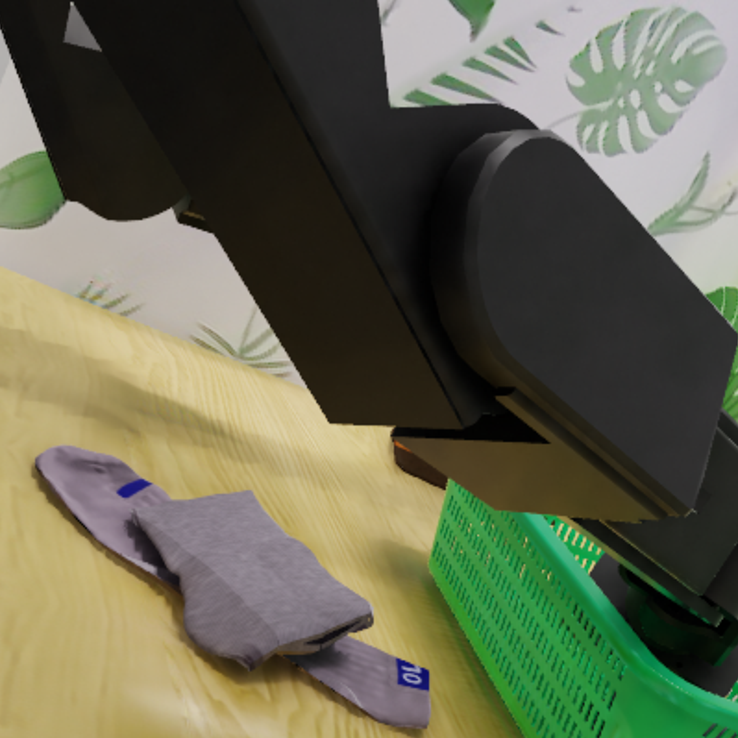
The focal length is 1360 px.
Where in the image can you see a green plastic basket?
(474, 587)

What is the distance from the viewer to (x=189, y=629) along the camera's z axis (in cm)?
66.3

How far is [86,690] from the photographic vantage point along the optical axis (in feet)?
1.91

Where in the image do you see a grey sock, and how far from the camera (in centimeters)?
[230, 581], 68.5 centimeters

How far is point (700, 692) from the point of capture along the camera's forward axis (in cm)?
60.9

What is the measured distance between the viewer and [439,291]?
1.367 feet

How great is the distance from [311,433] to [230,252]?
635mm

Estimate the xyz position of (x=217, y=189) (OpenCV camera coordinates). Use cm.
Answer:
(-4.6, -5.5, 42.7)

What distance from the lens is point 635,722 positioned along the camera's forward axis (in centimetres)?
63.5

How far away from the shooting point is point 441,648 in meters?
0.81

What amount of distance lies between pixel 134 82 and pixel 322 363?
0.11 m

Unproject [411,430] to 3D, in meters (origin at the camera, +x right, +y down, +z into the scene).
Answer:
(0.016, 0.023, 0.510)

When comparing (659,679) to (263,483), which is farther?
(263,483)

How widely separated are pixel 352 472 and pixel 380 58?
2.131 feet

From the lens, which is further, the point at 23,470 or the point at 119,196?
the point at 119,196

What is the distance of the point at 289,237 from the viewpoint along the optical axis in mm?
423

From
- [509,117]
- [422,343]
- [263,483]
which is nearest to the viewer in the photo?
[422,343]

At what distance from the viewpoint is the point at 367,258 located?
409mm
